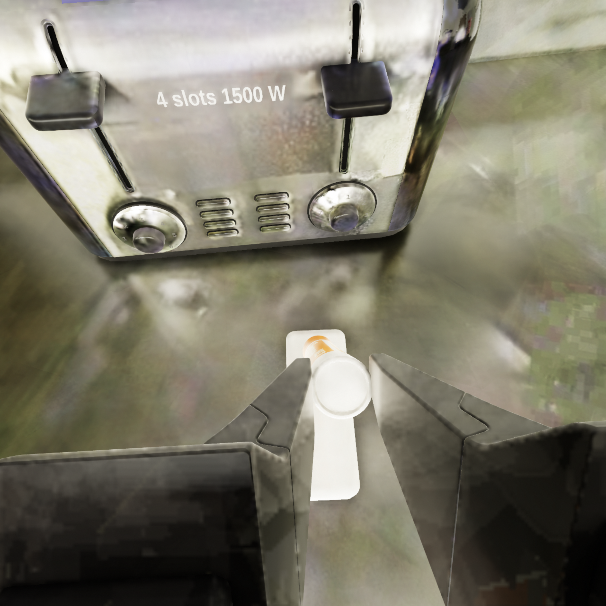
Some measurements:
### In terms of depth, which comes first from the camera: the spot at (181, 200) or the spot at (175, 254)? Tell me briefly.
The spot at (181, 200), I think.

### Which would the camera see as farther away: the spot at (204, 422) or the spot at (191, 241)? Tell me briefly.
That's the spot at (191, 241).

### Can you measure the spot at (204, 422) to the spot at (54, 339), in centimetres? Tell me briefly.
approx 13.3cm

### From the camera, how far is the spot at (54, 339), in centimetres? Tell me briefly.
Depth: 28.2cm.

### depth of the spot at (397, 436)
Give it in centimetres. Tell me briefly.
I'd estimate 8.6cm.

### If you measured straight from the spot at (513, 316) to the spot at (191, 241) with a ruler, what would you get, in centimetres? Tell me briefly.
Straight line: 25.0cm.

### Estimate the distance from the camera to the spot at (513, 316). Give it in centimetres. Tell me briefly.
Maybe 28.4cm.

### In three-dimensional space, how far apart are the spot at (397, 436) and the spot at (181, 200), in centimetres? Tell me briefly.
22.5cm or so.

